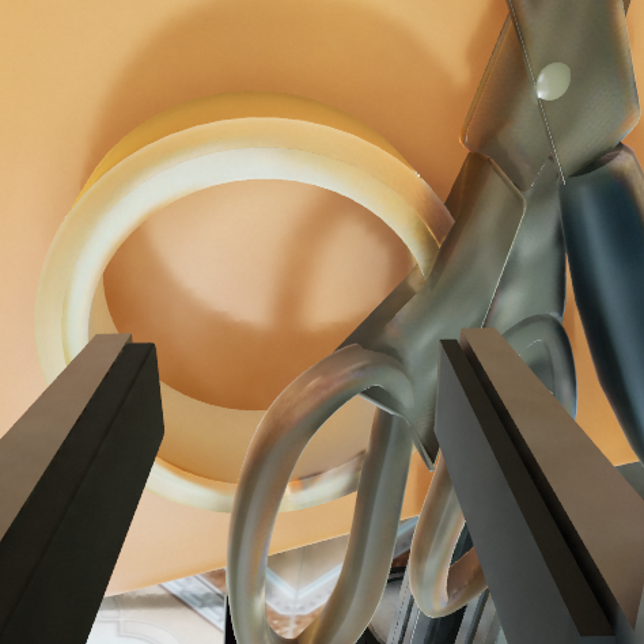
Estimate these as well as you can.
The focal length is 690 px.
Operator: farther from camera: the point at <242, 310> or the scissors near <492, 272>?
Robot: The point at <242, 310>.
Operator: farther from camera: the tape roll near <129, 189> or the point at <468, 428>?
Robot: The tape roll near <129, 189>.
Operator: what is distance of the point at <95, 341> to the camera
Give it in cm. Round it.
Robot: About 8 cm.
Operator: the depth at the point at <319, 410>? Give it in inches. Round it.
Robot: About 5 in.
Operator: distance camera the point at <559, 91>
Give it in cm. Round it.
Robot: About 14 cm.
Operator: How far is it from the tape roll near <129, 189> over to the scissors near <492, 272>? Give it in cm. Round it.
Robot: About 7 cm.
